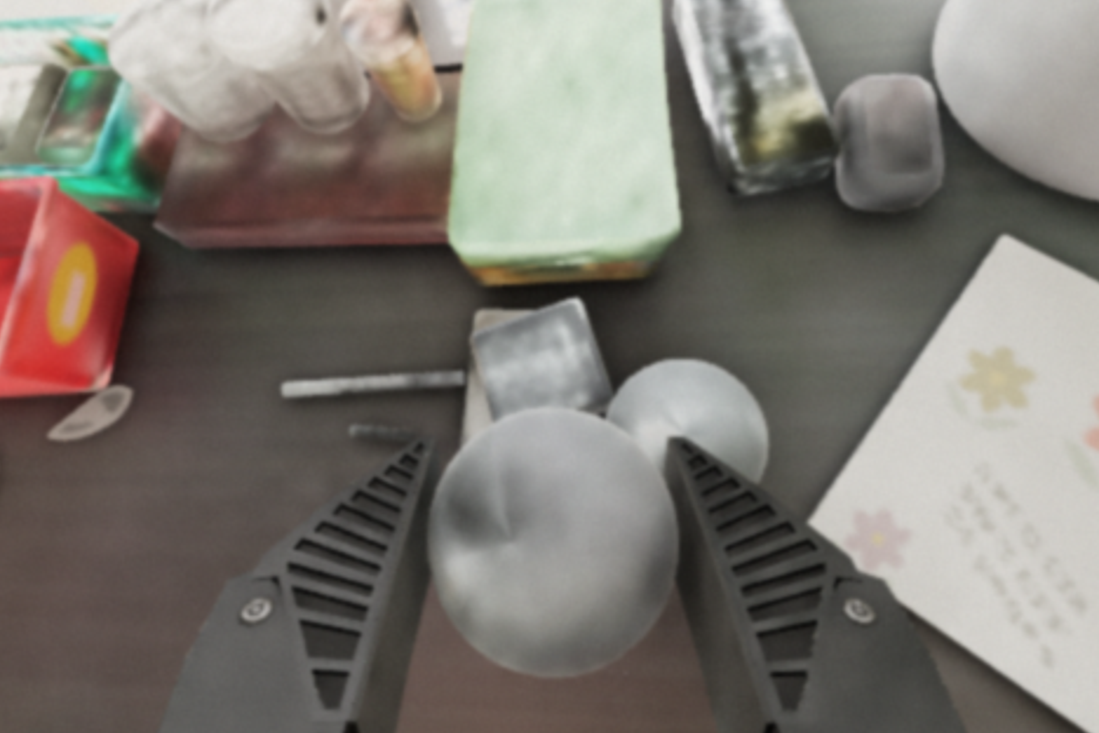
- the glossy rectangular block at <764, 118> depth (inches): 9.5
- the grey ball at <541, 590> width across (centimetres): 5.2
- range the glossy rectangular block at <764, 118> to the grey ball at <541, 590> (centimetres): 22.0
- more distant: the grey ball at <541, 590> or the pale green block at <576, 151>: pale green block
